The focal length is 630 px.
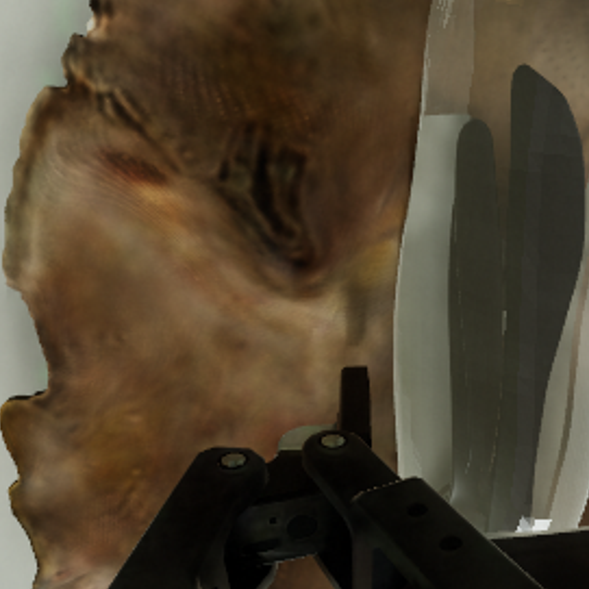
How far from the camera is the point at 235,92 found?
0.120 metres

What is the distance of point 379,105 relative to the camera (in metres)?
0.130

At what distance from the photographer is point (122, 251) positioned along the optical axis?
14.3 centimetres

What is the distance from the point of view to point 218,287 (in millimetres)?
148

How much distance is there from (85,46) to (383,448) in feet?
0.434

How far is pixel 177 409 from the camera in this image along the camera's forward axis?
0.547 feet

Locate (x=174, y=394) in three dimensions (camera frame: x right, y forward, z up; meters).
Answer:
(-0.032, 0.164, -0.026)

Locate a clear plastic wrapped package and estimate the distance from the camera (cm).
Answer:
[509,253], 11.5 cm

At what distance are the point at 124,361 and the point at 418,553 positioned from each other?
0.318 ft

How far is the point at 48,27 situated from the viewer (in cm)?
16.1

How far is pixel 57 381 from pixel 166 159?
6.1 centimetres

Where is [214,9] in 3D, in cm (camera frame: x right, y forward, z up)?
(-1.7, 11.7, 5.7)

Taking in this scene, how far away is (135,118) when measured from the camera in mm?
117

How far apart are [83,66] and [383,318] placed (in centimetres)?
9.5

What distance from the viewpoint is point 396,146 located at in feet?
0.440
